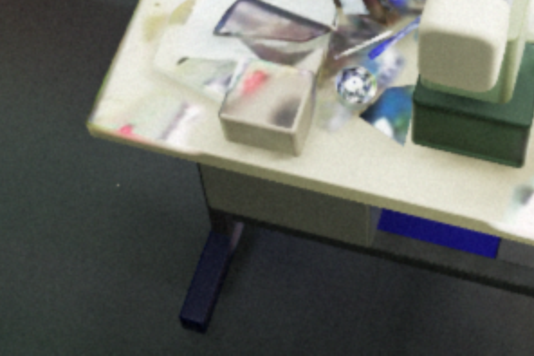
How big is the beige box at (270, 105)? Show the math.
Physical size: about 13.1 cm
Edges: (224, 95), (313, 116)
Size in pixels = sqrt((313 - 224)^2 + (116 - 95)^2) = 91 px
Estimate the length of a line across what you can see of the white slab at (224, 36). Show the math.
Physical size: about 24.7 cm
Edges: (167, 22), (324, 61)
Size in pixels = sqrt((324 - 167)^2 + (61 - 22)^2) = 162 px
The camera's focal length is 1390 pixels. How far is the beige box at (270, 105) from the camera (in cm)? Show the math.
Depth = focal length * physical size / size in pixels = 1390 * 13.1 / 91 = 200.1 cm
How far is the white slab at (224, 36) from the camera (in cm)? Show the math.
Depth = focal length * physical size / size in pixels = 1390 * 24.7 / 162 = 211.9 cm
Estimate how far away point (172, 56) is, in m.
2.051
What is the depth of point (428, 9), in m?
1.656
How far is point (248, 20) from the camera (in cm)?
205.9
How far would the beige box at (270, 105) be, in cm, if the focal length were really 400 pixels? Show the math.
Depth = focal length * physical size / size in pixels = 400 * 13.1 / 91 = 57.6 cm
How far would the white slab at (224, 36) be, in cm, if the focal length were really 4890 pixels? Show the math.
Depth = focal length * physical size / size in pixels = 4890 * 24.7 / 162 = 745.6 cm
